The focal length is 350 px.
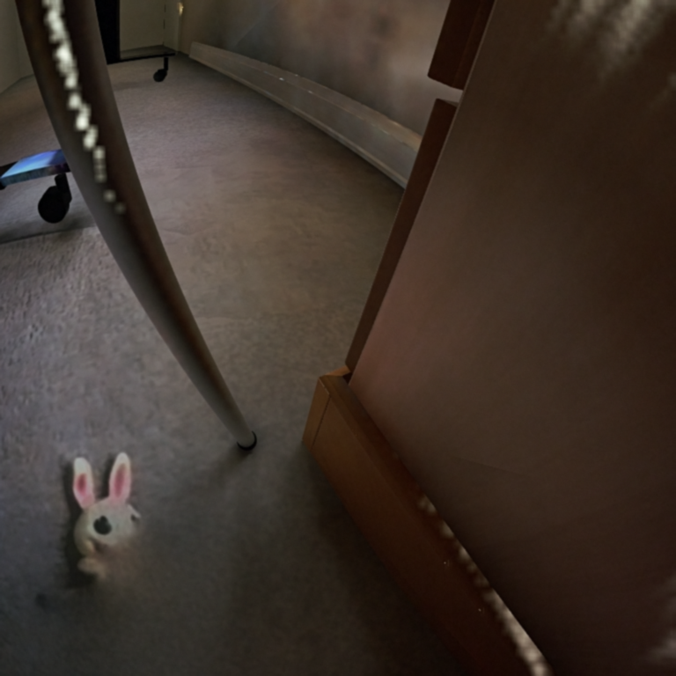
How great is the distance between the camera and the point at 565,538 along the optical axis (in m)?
0.095

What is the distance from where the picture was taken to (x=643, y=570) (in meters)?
0.065

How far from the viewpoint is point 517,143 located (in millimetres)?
74

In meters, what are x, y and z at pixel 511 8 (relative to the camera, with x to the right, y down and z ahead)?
(0.046, -0.086, 0.053)

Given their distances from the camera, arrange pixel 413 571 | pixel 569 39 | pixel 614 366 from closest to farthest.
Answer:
pixel 569 39 < pixel 614 366 < pixel 413 571

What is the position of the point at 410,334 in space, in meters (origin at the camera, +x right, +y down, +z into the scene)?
(0.030, -0.001, 0.142)

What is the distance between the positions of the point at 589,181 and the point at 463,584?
7.43 inches

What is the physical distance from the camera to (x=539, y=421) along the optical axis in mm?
97

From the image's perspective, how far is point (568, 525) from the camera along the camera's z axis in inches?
3.68

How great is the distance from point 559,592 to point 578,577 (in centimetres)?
1.8

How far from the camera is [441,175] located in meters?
0.100

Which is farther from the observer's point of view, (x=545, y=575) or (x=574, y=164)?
(x=545, y=575)

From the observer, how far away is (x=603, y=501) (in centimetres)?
7.9

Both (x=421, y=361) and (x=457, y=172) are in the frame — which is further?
(x=421, y=361)

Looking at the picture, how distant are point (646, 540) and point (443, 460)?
97 mm

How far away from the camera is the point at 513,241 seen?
0.087 metres

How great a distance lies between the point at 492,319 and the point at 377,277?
60 mm

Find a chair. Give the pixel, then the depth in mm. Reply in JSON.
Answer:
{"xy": [84, 80], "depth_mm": 38}
